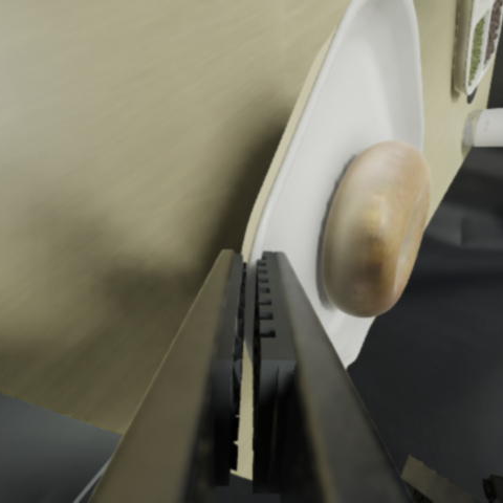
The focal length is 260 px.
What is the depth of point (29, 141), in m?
0.09
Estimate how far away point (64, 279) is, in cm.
10.2
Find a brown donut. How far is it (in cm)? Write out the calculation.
Location: (376, 279)
Endpoints: (350, 315), (399, 140)
Span in the image = √((399 - 350)² + (315 - 140)²) = 182 px
Real span ≈ 7.2 cm
Distance from the camera = focal length × real span / span in the image = 260 × 7.2 / 182 = 10.3 cm
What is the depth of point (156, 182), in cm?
11.7
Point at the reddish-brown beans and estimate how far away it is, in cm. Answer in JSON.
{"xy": [489, 44], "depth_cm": 39.4}
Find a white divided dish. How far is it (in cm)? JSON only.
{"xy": [466, 17], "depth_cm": 31.4}
